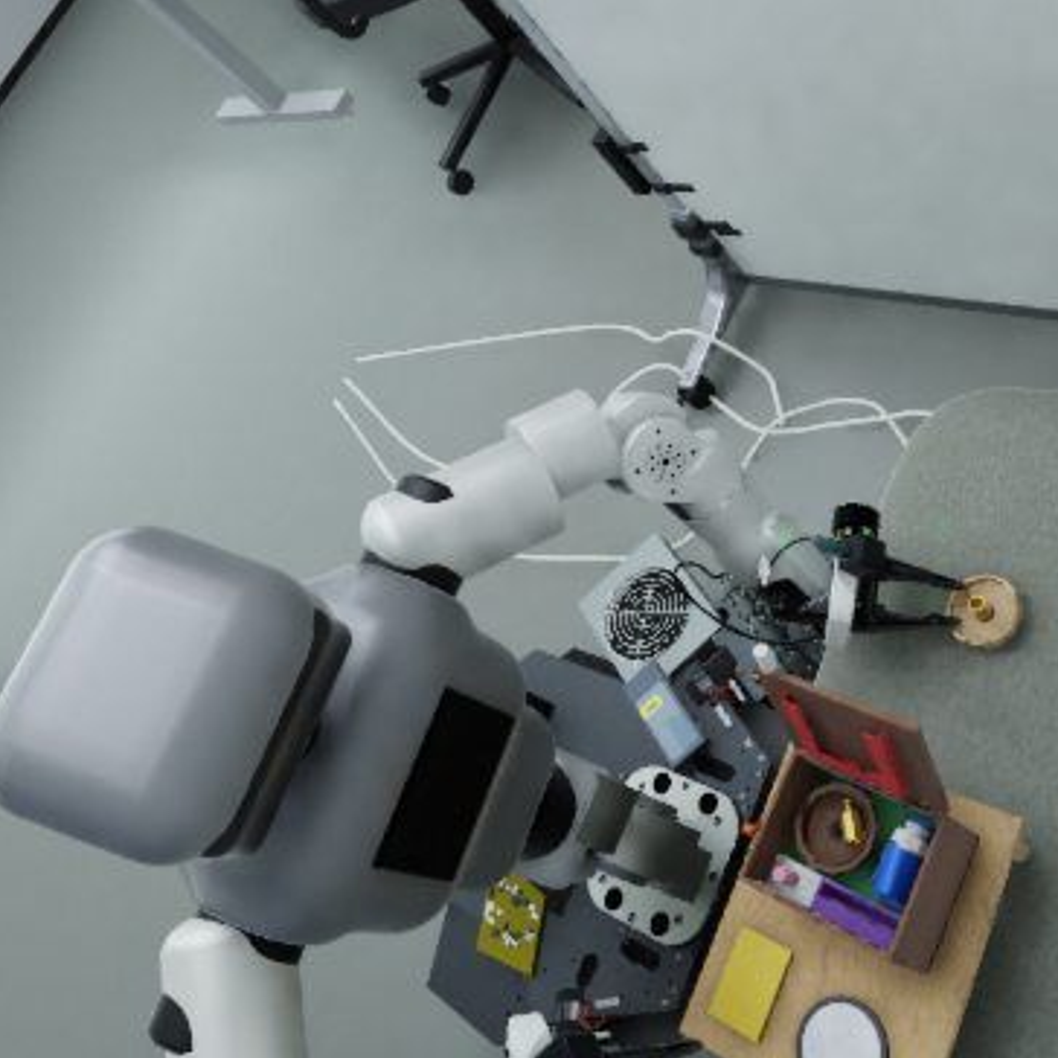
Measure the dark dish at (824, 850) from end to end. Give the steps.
Actual size ≈ 6.5 cm
Opposite edges: (808, 860), (868, 799)
Apparent size = sqrt((868 - 808)^2 + (860 - 799)^2) = 86 px
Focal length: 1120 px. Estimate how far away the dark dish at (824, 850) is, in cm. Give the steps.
Depth = focal length * actual size / apparent size = 1120 * 6.5 / 86 = 84.7 cm
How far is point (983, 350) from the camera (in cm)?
158.5
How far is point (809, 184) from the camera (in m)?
1.45
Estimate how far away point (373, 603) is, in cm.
79.6
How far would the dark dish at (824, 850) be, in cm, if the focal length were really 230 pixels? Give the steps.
Depth = focal length * actual size / apparent size = 230 * 6.5 / 86 = 17.4 cm
